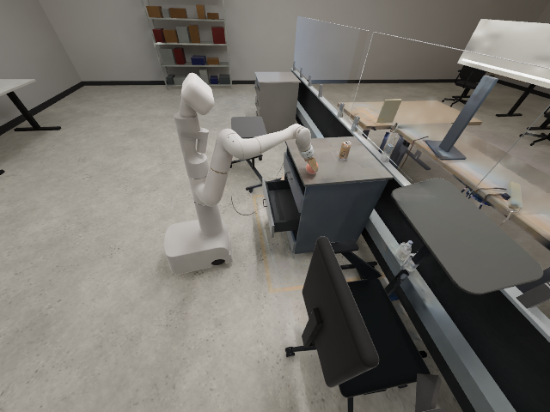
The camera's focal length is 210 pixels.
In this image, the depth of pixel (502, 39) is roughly 1457 mm.
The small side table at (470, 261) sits 813 mm from the camera.
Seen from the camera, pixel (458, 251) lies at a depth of 849 mm.
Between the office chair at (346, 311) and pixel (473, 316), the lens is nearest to the office chair at (346, 311).
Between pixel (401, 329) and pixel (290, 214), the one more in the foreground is pixel (401, 329).
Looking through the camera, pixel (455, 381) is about 1196 mm away.
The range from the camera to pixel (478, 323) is 1048 mm.
